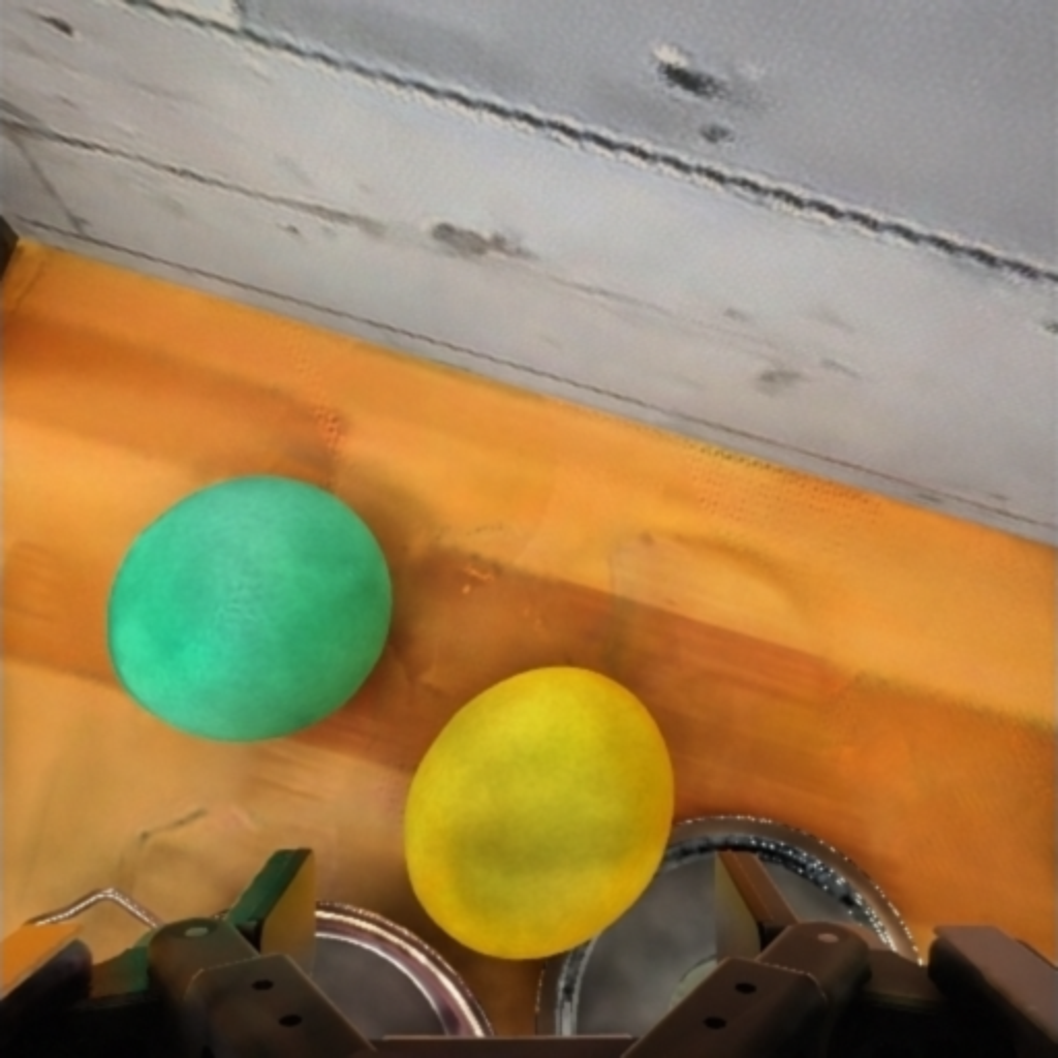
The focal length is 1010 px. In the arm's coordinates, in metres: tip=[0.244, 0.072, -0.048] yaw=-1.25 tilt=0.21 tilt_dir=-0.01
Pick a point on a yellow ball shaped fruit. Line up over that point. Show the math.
Yellow ball shaped fruit: at (544, 794)
Where the gripper would land: (510, 888)
Error right in the picture ≈ 0.007 m
Error up in the picture ≈ 0.019 m
Picture right, in the arm's axes = (cos(yaw), sin(yaw)) = (cos(-1.25), sin(-1.25)) = (0.315, -0.949)
Picture up, in the arm's axes = (-sin(yaw), cos(yaw)) = (0.949, 0.315)
Move = error right · picture right + error up · picture up = 0.007 · (0.315, -0.949) + 0.019 · (0.949, 0.315) = (0.020, -0.001) m
Goal = tip + move = (0.244, 0.072) + (0.020, -0.001) = (0.264, 0.071) m
Distance to move = √(0.020² + (-0.001)²) = 0.02002 m
Lined up already (within 0.02 m)? 0.02002 ≥ 0.02, so no
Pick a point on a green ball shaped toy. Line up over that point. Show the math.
Green ball shaped toy: at (218, 654)
Where the gripper would land: (510, 888)
Error right in the picture ≈ -0.060 m
Error up in the picture ≈ 0.046 m
Picture right, in the arm's axes = (cos(yaw), sin(yaw)) = (cos(-1.25), sin(-1.25)) = (0.315, -0.949)
Picture up, in the arm's axes = (-sin(yaw), cos(yaw)) = (0.949, 0.315)
Move = error right · picture right + error up · picture up = -0.060 · (0.315, -0.949) + 0.046 · (0.949, 0.315) = (0.025, 0.071) m
Goal = tip + move = (0.244, 0.072) + (0.025, 0.071) = (0.269, 0.143) m
Distance to move = √(0.025² + 0.071²) = 0.075 m
Lined up already (within 0.02 m)? 0.075 ≥ 0.02, so no
